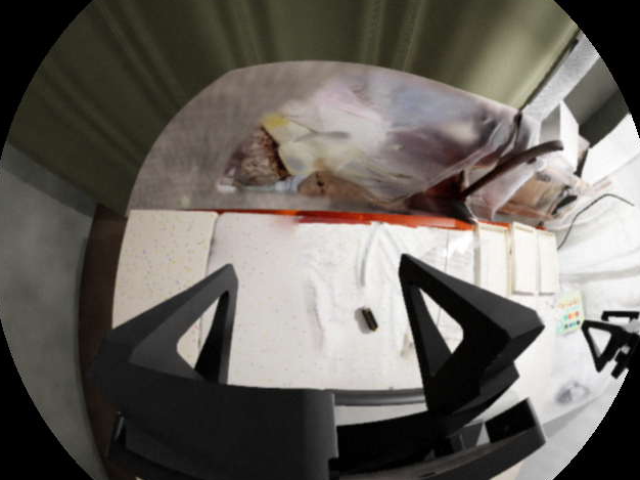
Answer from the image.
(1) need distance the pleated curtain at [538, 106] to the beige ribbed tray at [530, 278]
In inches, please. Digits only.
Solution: 20.6
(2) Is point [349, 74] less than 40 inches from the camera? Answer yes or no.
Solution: Yes
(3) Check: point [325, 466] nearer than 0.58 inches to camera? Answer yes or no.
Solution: No
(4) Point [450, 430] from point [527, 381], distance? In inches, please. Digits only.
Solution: 33.5
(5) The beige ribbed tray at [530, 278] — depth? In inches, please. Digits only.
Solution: 20.4
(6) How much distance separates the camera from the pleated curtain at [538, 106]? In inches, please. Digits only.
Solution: 12.0
